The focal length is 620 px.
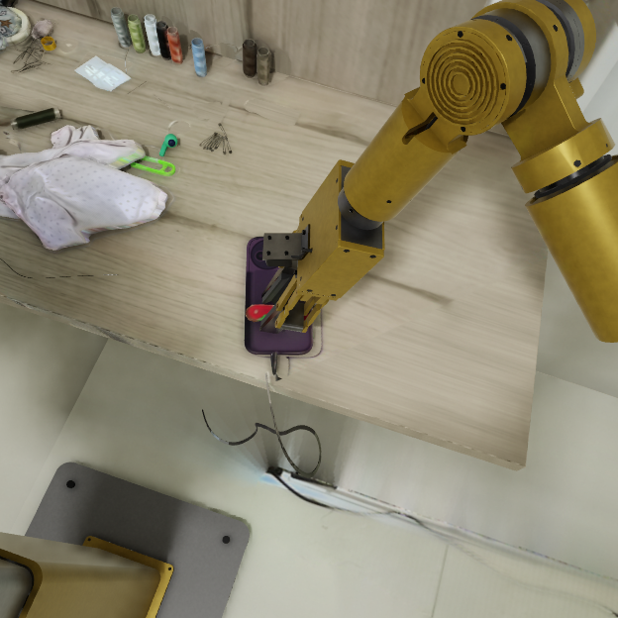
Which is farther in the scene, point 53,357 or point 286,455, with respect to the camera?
point 53,357

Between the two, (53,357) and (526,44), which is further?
(53,357)

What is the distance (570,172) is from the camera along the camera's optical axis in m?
0.369

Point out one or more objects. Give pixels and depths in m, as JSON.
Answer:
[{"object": "thin grey cable", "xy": [307, 474], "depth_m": 0.683}, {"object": "white packet", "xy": [109, 81], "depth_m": 0.848}, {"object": "green spool", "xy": [137, 26], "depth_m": 0.832}, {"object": "pale dotted garment", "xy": [83, 175], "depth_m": 0.735}]

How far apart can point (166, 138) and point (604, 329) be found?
0.597 m

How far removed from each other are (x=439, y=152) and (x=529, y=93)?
0.061 m

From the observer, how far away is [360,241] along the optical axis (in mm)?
480

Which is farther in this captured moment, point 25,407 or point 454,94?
point 25,407

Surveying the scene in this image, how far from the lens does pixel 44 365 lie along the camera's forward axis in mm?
1466

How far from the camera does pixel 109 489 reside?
4.360 feet

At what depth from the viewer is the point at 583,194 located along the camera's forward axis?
0.367 meters

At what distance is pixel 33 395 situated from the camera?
4.713ft

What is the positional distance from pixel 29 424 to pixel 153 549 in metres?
0.413

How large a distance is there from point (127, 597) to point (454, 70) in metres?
0.962

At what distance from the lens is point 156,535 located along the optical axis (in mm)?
1298

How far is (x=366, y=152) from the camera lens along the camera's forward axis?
435 mm

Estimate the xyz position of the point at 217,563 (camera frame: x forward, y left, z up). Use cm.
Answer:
(128.3, 19.1, -52.9)

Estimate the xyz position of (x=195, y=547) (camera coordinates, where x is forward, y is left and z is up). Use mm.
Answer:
(1293, 238, -499)
